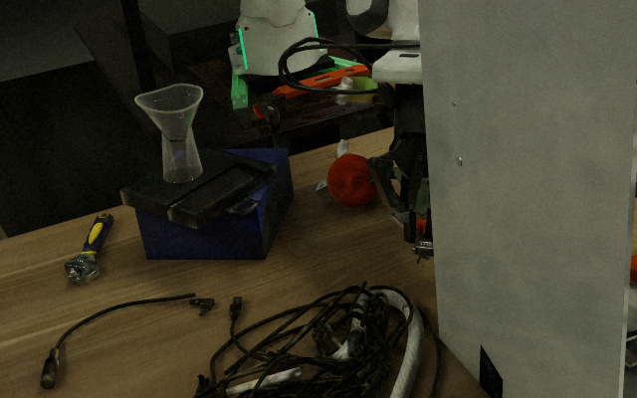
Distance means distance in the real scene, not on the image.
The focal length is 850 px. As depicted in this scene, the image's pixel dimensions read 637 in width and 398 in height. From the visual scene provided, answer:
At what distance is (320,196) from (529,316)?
23.06 inches

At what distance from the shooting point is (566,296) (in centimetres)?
66.0

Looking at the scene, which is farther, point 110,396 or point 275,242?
point 275,242

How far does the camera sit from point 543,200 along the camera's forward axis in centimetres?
65.4

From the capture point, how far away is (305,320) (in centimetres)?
100.4

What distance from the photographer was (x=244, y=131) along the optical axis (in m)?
1.462

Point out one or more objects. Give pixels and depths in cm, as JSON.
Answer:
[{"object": "black rectangular slab", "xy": [226, 175], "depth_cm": 114.0}, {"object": "black cable", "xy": [47, 371], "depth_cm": 94.9}, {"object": "clear cup", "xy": [169, 107], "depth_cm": 115.7}]

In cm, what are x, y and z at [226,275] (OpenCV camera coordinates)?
(-12.0, 10.0, 111.4)

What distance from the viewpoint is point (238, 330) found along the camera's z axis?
1003 mm

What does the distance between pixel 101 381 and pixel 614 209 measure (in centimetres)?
61.3

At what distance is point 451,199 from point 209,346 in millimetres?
347

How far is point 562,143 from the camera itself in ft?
1.996

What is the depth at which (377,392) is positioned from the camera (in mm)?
845

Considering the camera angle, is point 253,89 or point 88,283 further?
point 253,89

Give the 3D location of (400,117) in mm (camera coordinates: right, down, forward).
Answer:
(92, -91, 951)

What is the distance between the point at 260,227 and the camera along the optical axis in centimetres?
111.2

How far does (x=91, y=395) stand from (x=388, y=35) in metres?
0.532

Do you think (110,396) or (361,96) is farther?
(361,96)
